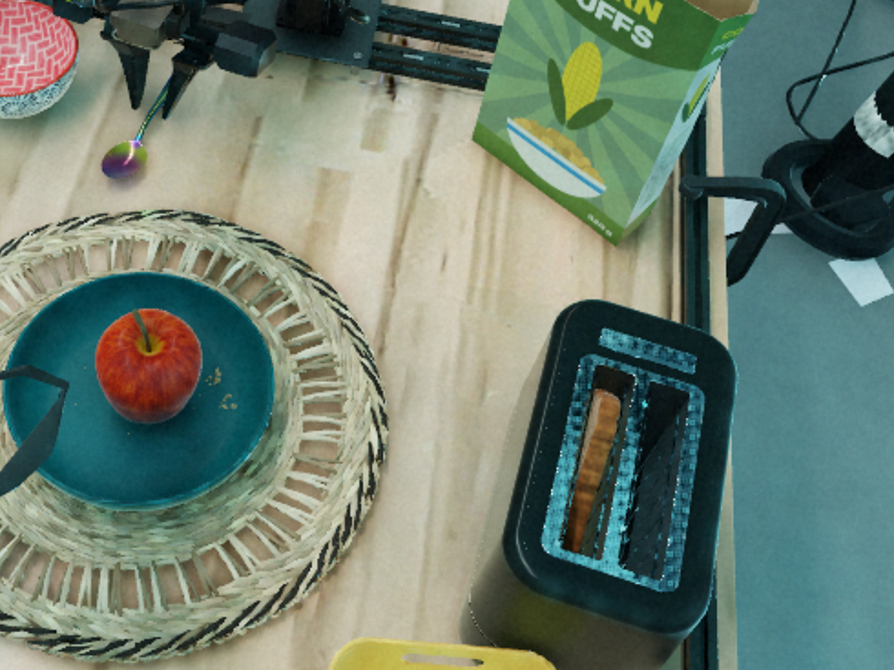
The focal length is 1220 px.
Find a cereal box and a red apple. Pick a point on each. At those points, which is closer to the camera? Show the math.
Cereal box: pixel (601, 110), depth ≈ 98.1 cm
Red apple: pixel (130, 364), depth ≈ 84.1 cm
Depths: 84.1 < 98.1
Closer: red apple
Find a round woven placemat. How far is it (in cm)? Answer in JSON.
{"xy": [62, 627], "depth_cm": 81.4}
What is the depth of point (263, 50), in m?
1.019
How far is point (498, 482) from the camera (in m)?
0.841
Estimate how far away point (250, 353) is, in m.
0.937
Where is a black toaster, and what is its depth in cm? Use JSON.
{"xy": [606, 627], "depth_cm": 71.5}
